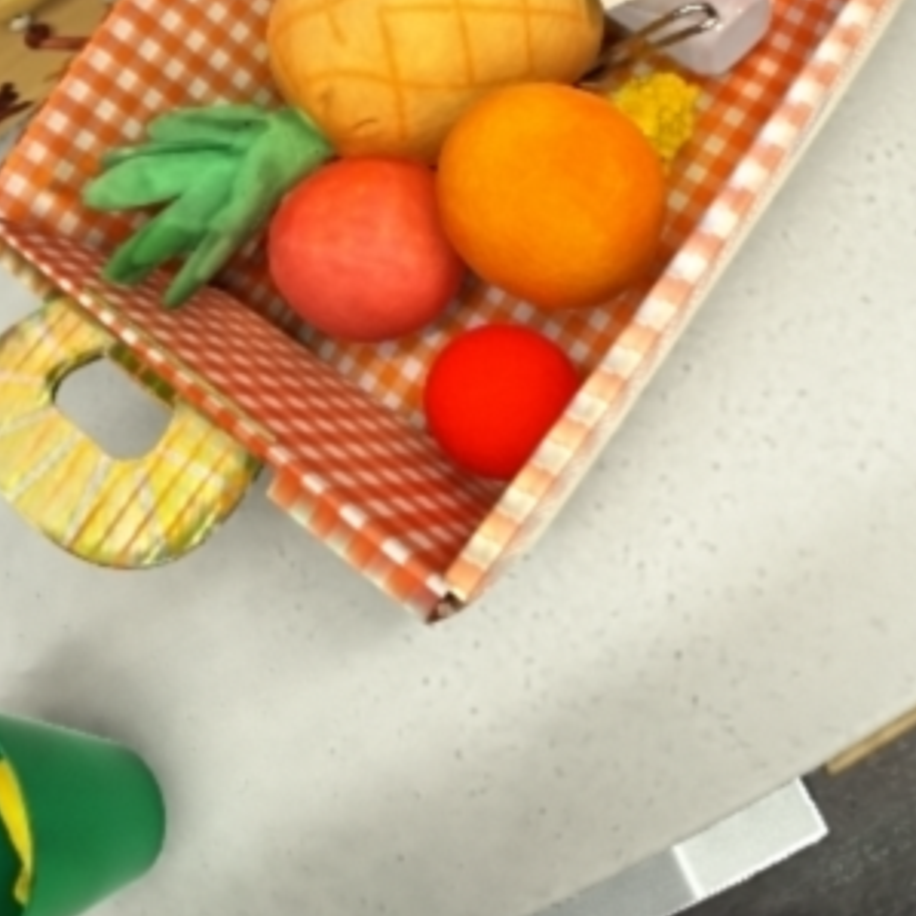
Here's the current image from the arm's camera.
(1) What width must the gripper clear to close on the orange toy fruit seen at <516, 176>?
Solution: About 2.3 in
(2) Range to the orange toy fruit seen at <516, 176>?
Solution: About 8.5 in
